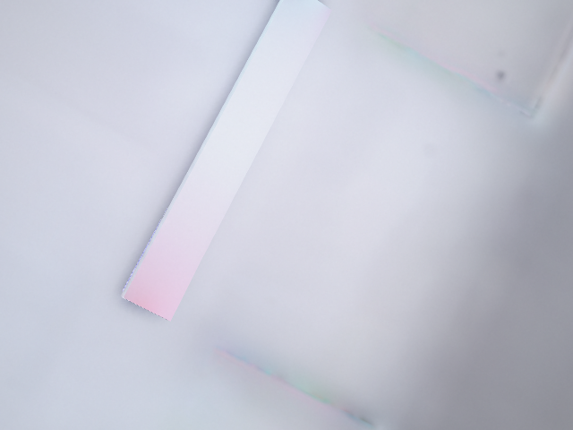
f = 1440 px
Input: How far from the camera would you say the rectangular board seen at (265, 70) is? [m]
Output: 1.015
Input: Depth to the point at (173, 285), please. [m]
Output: 1.008
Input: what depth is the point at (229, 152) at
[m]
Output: 1.012
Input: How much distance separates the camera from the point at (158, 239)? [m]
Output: 0.998
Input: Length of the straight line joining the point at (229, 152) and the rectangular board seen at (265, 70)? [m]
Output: 0.064
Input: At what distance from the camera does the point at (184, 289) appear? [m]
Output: 1.012
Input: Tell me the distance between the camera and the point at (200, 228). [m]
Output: 1.011
